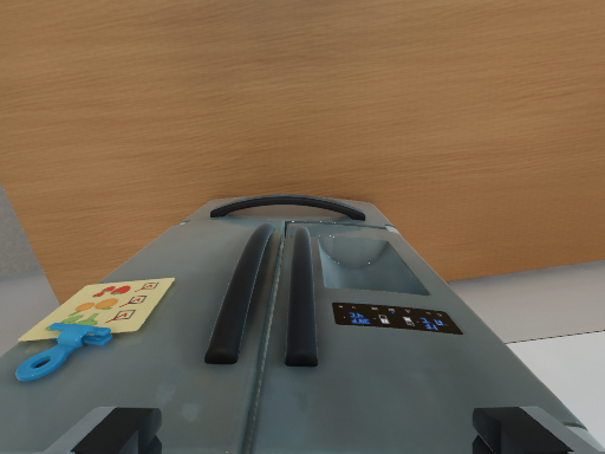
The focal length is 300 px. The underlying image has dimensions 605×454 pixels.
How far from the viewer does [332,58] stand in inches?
23.56

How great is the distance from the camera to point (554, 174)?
0.67 m

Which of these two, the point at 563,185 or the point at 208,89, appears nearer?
the point at 208,89

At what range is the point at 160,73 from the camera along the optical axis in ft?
2.00

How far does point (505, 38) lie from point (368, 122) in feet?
0.98

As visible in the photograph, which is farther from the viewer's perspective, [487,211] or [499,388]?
[487,211]

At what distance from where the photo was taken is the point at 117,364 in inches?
7.35

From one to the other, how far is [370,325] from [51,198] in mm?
786

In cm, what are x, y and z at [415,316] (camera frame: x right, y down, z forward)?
(9.3, 7.4, 25.0)

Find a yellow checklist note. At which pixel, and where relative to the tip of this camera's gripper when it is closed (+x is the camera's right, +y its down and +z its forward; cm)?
(97, 311), offset (-16.5, 1.5, 16.1)

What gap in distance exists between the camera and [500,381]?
0.19 m

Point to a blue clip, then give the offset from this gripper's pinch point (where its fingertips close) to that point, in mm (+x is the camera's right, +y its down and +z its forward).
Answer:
(77, 332), offset (-157, 20, 128)

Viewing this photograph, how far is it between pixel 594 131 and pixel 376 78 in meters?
0.48

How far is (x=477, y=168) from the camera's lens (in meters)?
0.66

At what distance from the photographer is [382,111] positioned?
0.63 m

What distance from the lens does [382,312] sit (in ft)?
0.82

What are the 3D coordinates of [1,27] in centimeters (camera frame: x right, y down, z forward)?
(-58.3, -38.6, 58.5)

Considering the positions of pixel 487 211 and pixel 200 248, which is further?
pixel 487 211

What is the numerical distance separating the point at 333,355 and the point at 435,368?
64 millimetres
